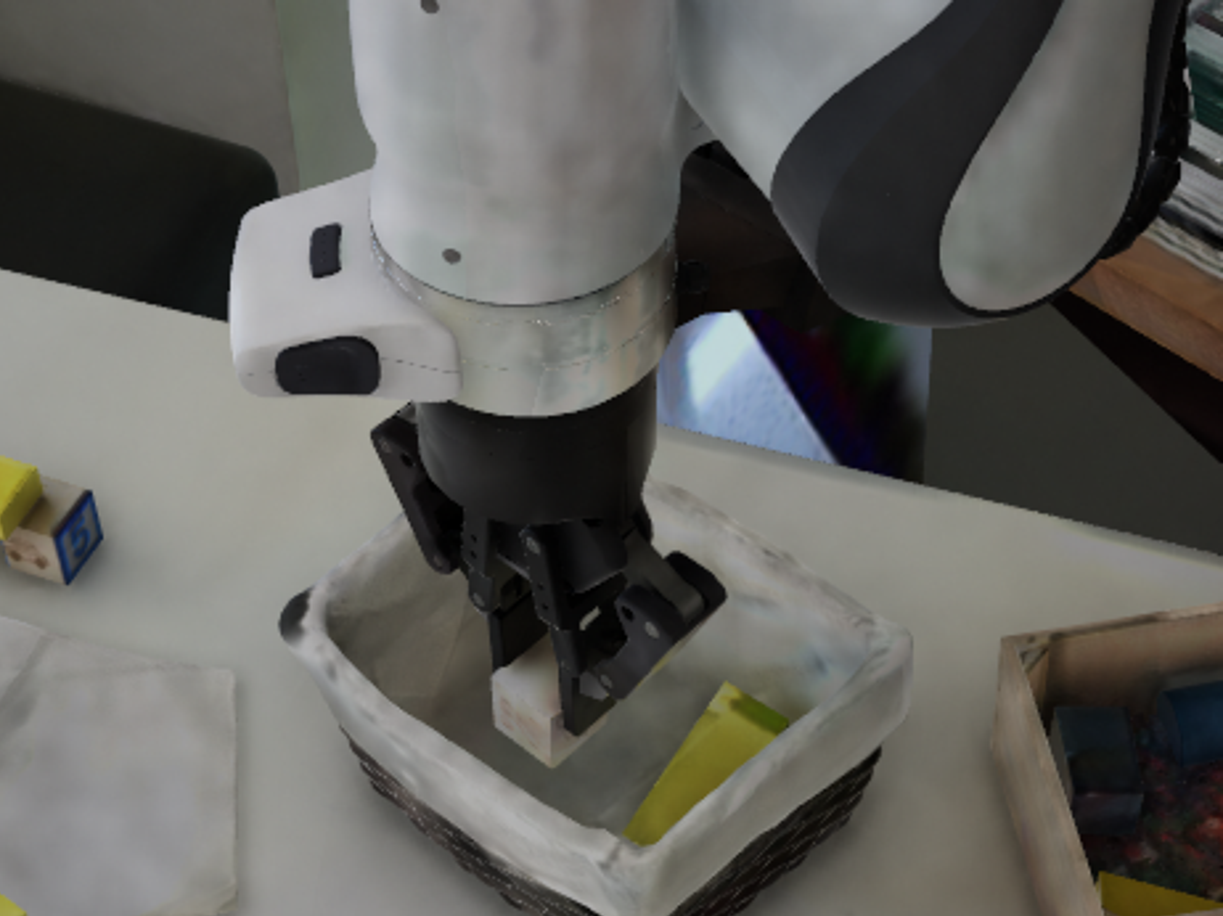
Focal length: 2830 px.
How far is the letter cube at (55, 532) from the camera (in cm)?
114.9
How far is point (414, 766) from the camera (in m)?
0.964
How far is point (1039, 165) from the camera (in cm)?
70.0
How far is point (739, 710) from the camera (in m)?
1.020
